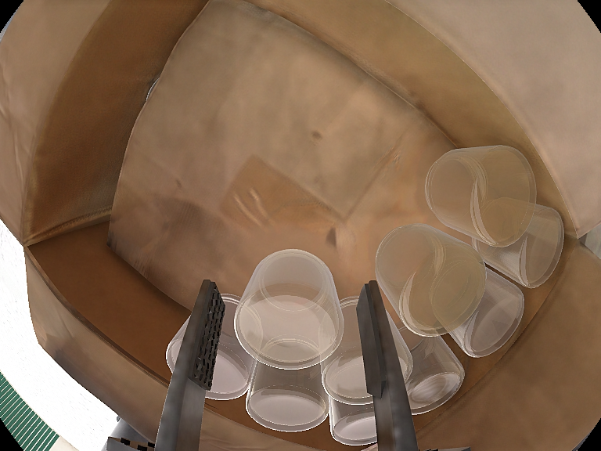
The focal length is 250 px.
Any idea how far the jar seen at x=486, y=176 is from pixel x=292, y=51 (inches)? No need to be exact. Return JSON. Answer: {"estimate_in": 6}
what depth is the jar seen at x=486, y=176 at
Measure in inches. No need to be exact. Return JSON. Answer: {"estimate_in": 4}
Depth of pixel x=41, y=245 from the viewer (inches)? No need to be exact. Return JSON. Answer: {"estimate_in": 5}
